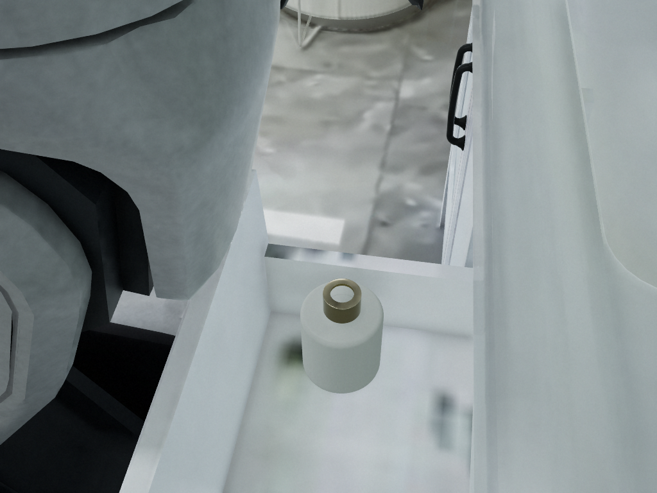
[INFO] the white bottle at x=344, y=363 camera range: 58.3 cm.
[INFO] nearer the camera, the point at x=231, y=261 or the point at x=599, y=409: The point at x=599, y=409.
[INFO] which nearer the point at x=1, y=224 vs the point at x=324, y=431: The point at x=1, y=224.
